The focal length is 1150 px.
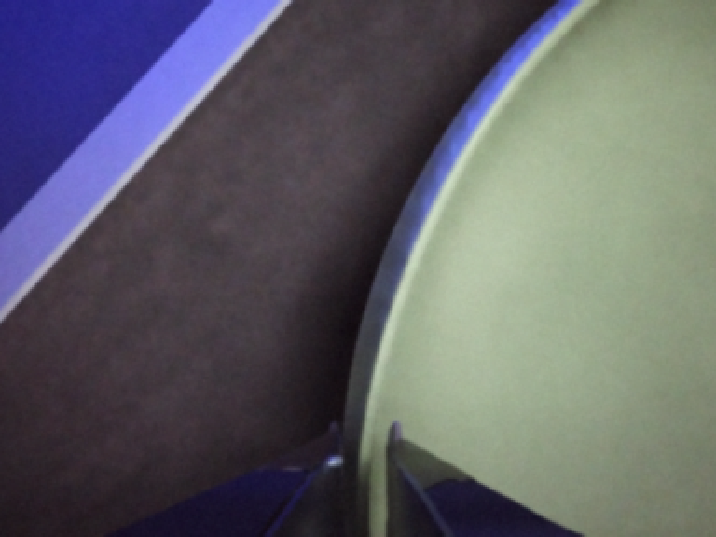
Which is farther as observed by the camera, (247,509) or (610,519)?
(610,519)

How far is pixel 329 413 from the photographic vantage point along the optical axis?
23.3cm

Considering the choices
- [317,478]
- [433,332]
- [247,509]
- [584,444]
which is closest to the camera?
[247,509]

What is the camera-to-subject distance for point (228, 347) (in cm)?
21.6

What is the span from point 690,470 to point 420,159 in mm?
117

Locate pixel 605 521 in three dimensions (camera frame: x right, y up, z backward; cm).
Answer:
(5.8, -6.0, -27.0)

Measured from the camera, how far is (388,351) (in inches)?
7.25

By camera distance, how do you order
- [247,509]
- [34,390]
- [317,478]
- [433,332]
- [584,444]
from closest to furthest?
[247,509], [317,478], [34,390], [433,332], [584,444]

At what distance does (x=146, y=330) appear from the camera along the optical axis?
207 millimetres

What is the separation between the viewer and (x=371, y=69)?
21.4 cm

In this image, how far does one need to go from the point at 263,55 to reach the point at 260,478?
0.250 ft

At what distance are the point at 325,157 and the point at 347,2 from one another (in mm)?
28

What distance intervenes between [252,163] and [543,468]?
9.8cm

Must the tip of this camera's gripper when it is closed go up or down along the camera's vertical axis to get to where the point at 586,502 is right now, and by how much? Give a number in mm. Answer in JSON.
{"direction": "down", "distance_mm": 21}

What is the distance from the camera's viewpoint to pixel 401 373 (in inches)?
8.61

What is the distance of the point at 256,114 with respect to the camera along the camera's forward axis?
205 mm

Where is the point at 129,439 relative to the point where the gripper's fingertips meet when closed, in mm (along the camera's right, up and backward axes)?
(-43, 2, -3)

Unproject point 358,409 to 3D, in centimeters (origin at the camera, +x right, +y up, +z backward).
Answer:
(0.0, -2.3, -18.9)

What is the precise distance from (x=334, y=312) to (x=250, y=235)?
25 millimetres

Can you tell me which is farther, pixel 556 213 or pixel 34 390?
pixel 556 213

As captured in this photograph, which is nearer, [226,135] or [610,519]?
[226,135]

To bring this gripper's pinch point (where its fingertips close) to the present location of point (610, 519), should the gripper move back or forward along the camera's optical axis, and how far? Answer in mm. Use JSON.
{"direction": "forward", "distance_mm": 63}

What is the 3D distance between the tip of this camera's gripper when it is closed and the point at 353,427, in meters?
0.019

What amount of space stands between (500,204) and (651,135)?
4.2 centimetres

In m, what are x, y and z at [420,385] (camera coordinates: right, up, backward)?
(0.012, -0.023, -0.223)

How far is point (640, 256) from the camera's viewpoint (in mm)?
249

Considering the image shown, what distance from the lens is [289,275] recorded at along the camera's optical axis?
218mm
